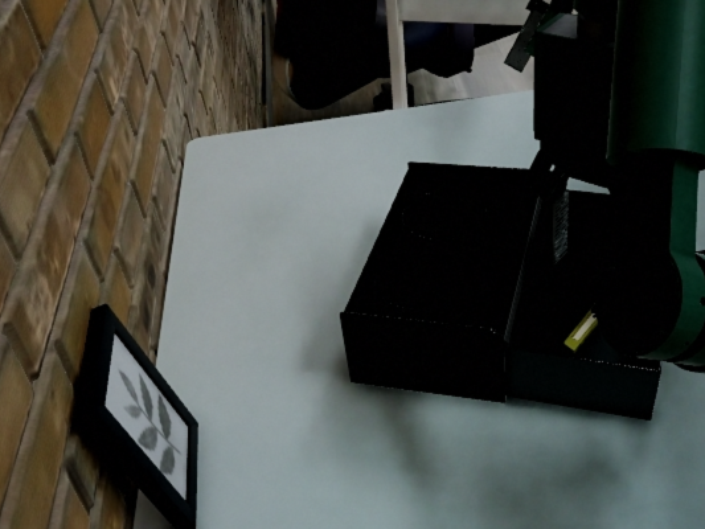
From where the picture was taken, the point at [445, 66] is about 2.13 meters away.
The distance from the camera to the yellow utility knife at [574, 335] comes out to 0.82 meters.
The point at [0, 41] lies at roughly 0.61 meters from the camera.
